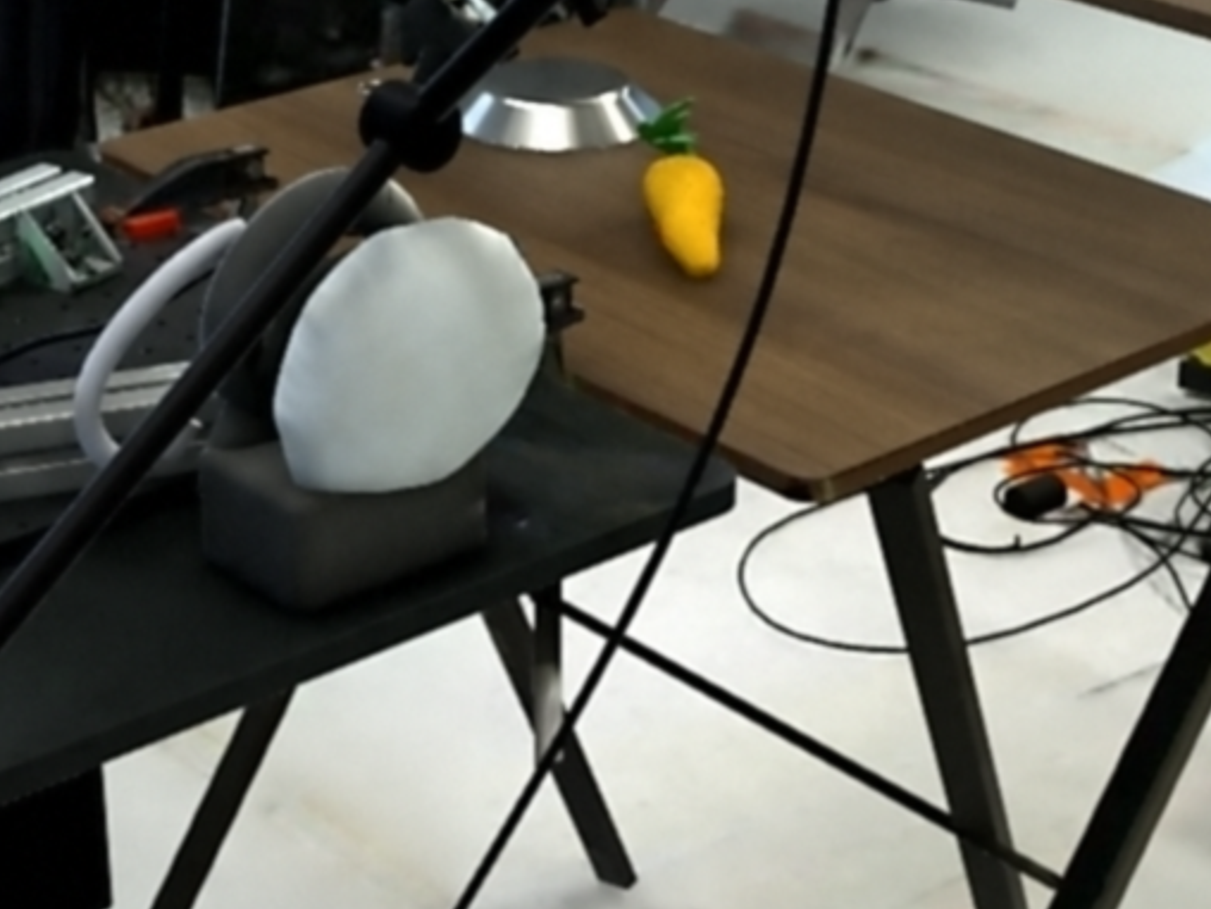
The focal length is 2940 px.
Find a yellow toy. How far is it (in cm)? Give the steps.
Pixel: (687, 213)
Edge pixels: (646, 201), (719, 181)
Size in pixels = √((719 - 646)² + (201 - 181)²) = 76 px
Real size ≈ 4.3 cm
Distance from the camera = focal length × real size / size in pixels = 2940 × 4.3 / 76 = 166.3 cm
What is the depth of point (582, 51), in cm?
198.9
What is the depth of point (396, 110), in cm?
120.8
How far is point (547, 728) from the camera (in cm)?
159.0
